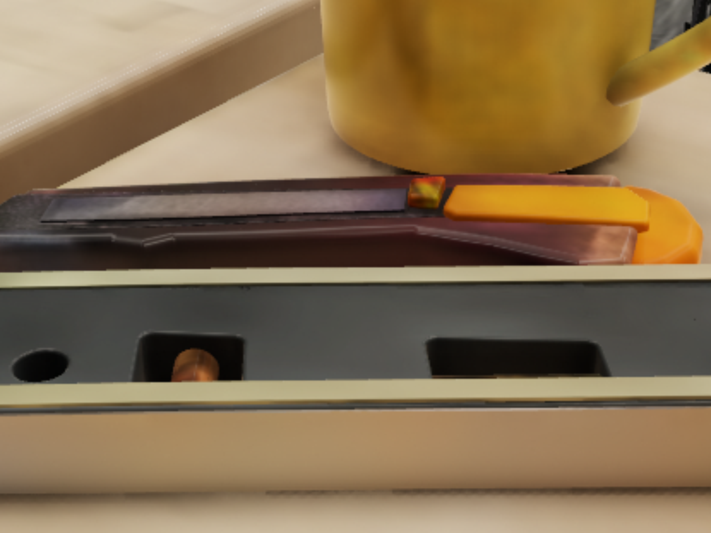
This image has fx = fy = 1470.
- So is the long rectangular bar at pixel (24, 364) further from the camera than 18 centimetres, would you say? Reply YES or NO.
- YES
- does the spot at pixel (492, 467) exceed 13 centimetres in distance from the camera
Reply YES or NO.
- YES
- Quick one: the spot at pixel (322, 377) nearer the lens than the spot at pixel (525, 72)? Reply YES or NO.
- YES
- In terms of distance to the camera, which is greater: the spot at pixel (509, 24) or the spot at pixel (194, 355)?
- the spot at pixel (509, 24)
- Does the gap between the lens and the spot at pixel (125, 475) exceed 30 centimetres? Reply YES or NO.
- NO
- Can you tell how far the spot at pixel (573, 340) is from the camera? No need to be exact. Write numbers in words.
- twenty-six centimetres
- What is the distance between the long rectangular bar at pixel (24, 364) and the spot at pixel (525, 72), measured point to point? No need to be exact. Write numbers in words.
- fourteen centimetres
